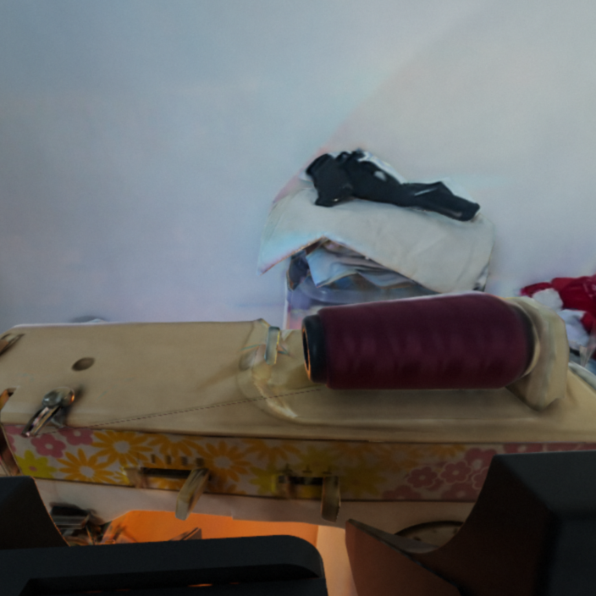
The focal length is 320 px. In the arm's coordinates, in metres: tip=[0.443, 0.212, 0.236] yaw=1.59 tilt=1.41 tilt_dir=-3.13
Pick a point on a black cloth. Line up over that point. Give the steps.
Black cloth: pixel (331, 168)
Where the gripper would land: below the image
Gap right in the image ≈ 0.074 m
Gap up in the image ≈ 0.363 m
Image right, in the arm's axes = (cos(yaw), sin(yaw)) = (cos(1.59), sin(1.59)) = (-0.019, 1.000)
Image up, in the arm's axes = (-sin(yaw), cos(yaw)) = (-1.000, -0.019)
Move = gap right · image right + gap up · image up = 0.074 · (-0.019, 1.000) + 0.363 · (-1.000, -0.019) = (-0.364, 0.067) m
Target = tip + move = (0.443, 0.212) + (-0.364, 0.067) = (0.079, 0.279) m
Distance to move = √((-0.364)² + 0.067²) = 0.370 m
Lined up before the move (within 0.02 m)? 0.370 ≥ 0.02, so no
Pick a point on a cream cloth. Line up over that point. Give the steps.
Cream cloth: pixel (378, 228)
Where the gripper would land: below the image
Gap right in the image ≈ 0.108 m
Gap up in the image ≈ 0.240 m
Image right, in the arm's axes = (cos(yaw), sin(yaw)) = (cos(1.59), sin(1.59)) = (-0.019, 1.000)
Image up, in the arm's axes = (-sin(yaw), cos(yaw)) = (-1.000, -0.019)
Move = gap right · image right + gap up · image up = 0.108 · (-0.019, 1.000) + 0.240 · (-1.000, -0.019) = (-0.242, 0.103) m
Target = tip + move = (0.443, 0.212) + (-0.242, 0.103) = (0.201, 0.315) m
Distance to move = √((-0.242)² + 0.103²) = 0.263 m
Lined up before the move (within 0.02 m)? 0.263 ≥ 0.02, so no
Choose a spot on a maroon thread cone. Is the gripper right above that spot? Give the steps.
Maroon thread cone: pixel (428, 333)
Where the gripper would land: below the image
Gap right in the image ≈ 0.073 m
Gap up in the image ≈ 0.047 m
Image right, in the arm's axes = (cos(yaw), sin(yaw)) = (cos(1.59), sin(1.59)) = (-0.019, 1.000)
Image up, in the arm's axes = (-sin(yaw), cos(yaw)) = (-1.000, -0.019)
Move = gap right · image right + gap up · image up = 0.073 · (-0.019, 1.000) + 0.047 · (-1.000, -0.019) = (-0.048, 0.072) m
Target = tip + move = (0.443, 0.212) + (-0.048, 0.072) = (0.395, 0.284) m
Distance to move = √((-0.048)² + 0.072²) = 0.087 m
Lined up (within 0.02 m)? 0.087 ≥ 0.02, so no
